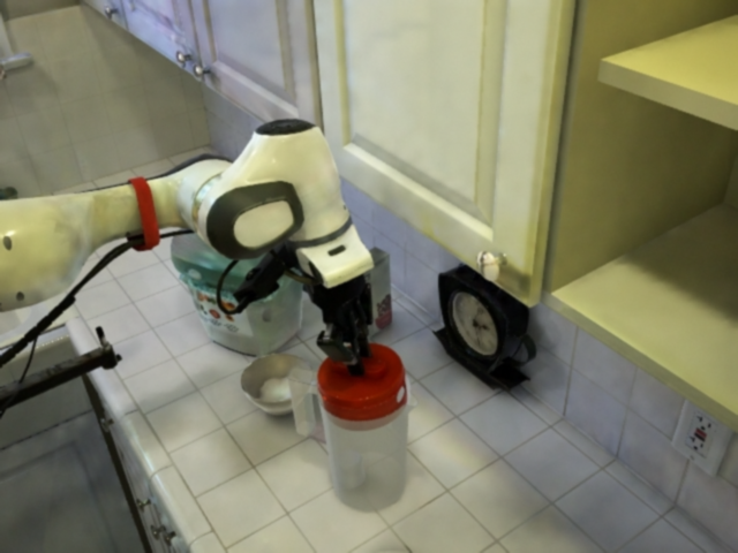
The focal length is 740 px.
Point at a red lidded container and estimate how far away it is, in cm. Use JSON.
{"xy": [389, 371], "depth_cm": 101.3}
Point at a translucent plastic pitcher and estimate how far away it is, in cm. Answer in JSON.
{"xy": [382, 471], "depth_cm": 106.7}
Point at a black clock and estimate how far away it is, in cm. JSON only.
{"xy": [496, 339], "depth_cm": 126.4}
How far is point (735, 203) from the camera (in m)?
0.836
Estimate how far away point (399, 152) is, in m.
0.825
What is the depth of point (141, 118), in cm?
206.0
